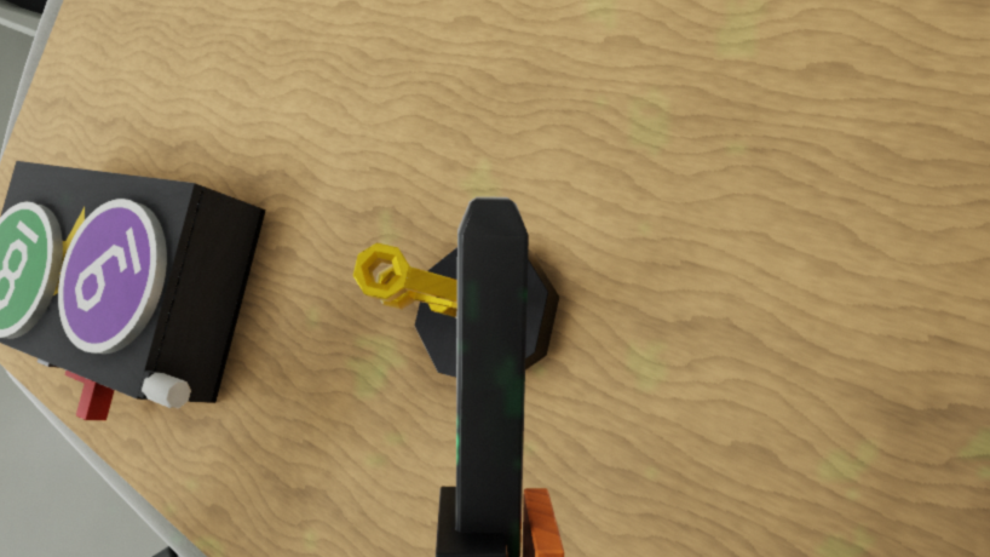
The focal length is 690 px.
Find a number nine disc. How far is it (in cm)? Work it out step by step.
Pixel: (101, 293)
Edges: (87, 352), (137, 202)
Size in the image = √((137 − 87)² + (352 − 202)²) = 158 px
True size ≈ 6.2 cm
Depth = focal length × true size ÷ size in the image = 690 × 6.2 ÷ 158 = 27.1 cm
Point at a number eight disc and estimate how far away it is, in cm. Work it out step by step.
Pixel: (9, 274)
Edges: (1, 337), (35, 203)
Size in the image = √((35 − 1)² + (337 − 203)²) = 138 px
True size ≈ 6.1 cm
Depth = focal length × true size ÷ size in the image = 690 × 6.1 ÷ 138 = 30.5 cm
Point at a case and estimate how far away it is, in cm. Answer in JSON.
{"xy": [212, 231], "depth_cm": 27.2}
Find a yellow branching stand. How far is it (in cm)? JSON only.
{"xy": [437, 317], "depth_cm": 22.9}
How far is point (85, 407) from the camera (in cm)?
29.0
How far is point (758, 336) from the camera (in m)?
0.188
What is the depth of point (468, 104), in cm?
25.1
